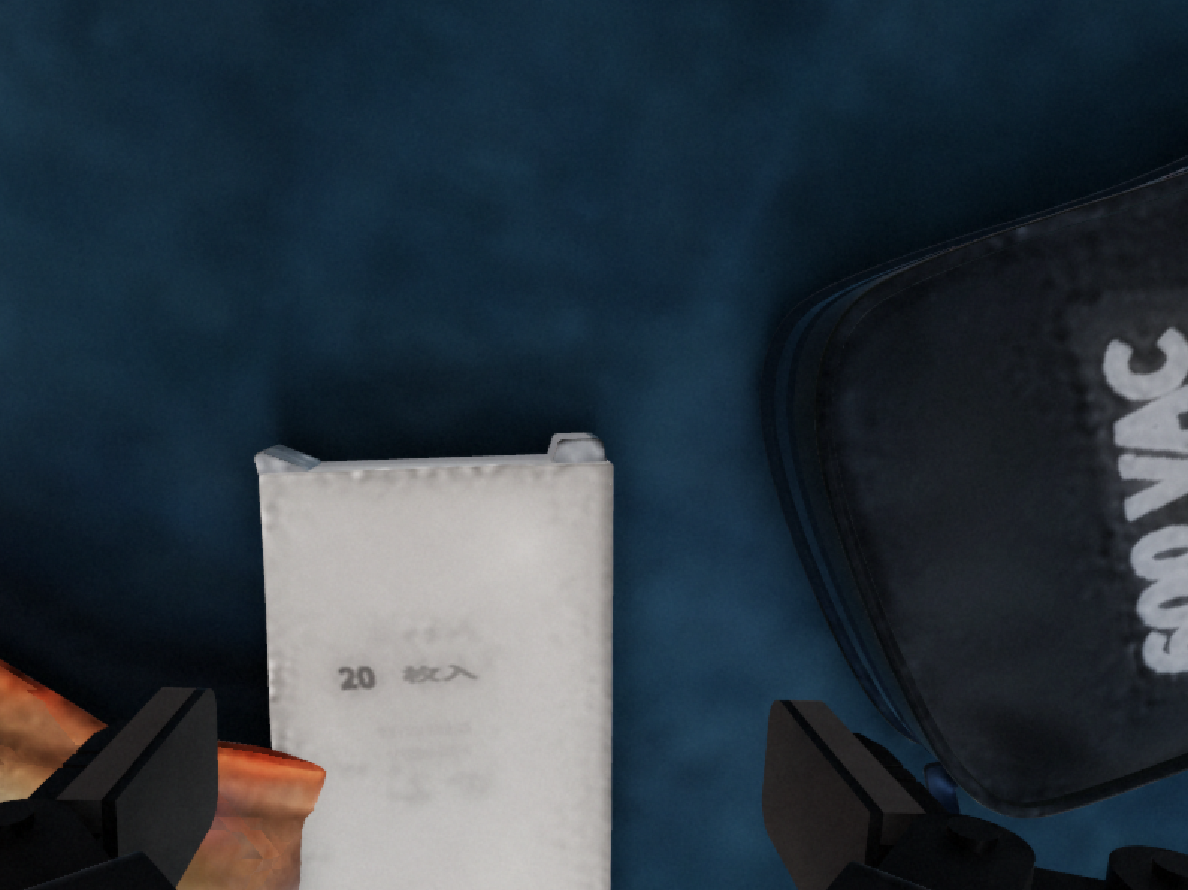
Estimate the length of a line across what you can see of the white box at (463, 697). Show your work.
Physical size ≈ 7.6 cm
Opposite edges: (269, 709), (612, 689)
Size in the image = √((612 - 269)² + (709 - 689)²) = 344 px
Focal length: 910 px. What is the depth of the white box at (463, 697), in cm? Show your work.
Distance from the camera = focal length × physical size / size in the image = 910 × 7.6 / 344 = 20.1 cm
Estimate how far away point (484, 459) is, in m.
0.207
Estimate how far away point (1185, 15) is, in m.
0.207
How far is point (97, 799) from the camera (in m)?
0.101
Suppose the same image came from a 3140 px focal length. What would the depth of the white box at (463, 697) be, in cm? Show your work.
Distance from the camera = focal length × physical size / size in the image = 3140 × 7.6 / 344 = 69.4 cm
